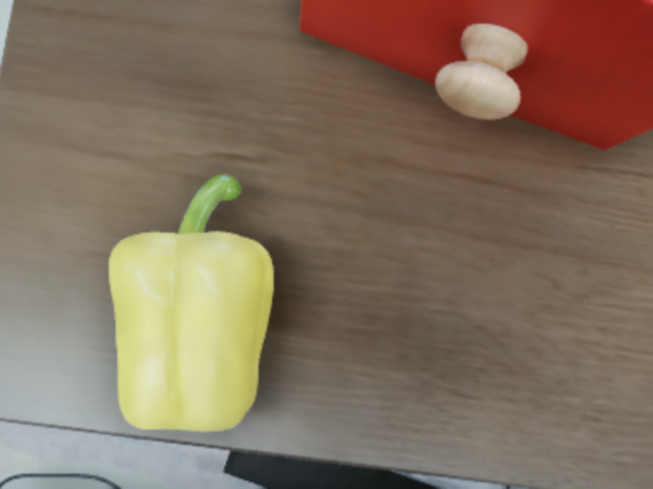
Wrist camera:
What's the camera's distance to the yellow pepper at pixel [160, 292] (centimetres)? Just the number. 19.0
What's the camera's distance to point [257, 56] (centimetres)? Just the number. 24.2
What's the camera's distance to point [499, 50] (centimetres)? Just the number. 18.7
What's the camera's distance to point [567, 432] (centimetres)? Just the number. 23.0
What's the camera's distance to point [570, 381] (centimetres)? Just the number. 23.2
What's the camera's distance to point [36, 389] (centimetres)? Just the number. 22.4
